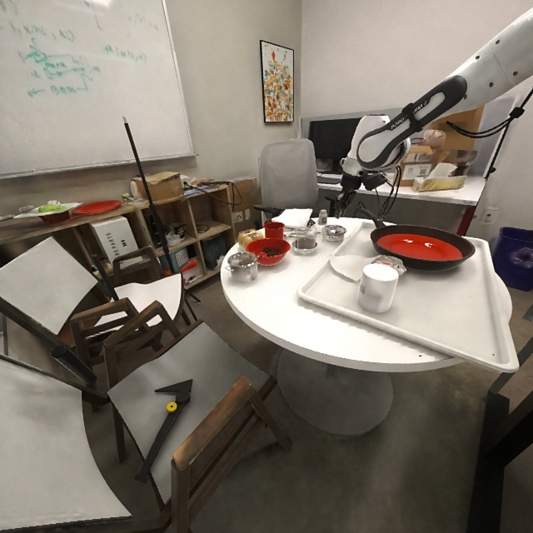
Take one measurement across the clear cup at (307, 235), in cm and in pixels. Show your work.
Actual span: about 12.0 cm
Endpoints: (296, 239), (326, 231)
Apparent span = sqrt((326 - 296)^2 + (239 - 231)^2) = 31 px
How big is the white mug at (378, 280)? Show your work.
Actual span: about 12.3 cm
Endpoints: (371, 311), (382, 264)
Apparent span = sqrt((382 - 371)^2 + (311 - 264)^2) = 48 px
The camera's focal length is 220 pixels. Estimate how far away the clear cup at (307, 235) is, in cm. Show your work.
Distance from the camera = focal length * actual span / apparent span = 220 * 12.0 / 31 = 85.2 cm
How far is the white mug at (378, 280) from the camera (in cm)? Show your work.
Distance from the camera = focal length * actual span / apparent span = 220 * 12.3 / 48 = 56.4 cm
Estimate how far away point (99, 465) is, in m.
0.914
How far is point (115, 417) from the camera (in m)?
0.835
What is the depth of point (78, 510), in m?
0.397
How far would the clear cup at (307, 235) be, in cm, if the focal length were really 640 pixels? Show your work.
Distance from the camera = focal length * actual span / apparent span = 640 * 12.0 / 31 = 247.7 cm
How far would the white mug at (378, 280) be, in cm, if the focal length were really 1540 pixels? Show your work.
Distance from the camera = focal length * actual span / apparent span = 1540 * 12.3 / 48 = 394.6 cm
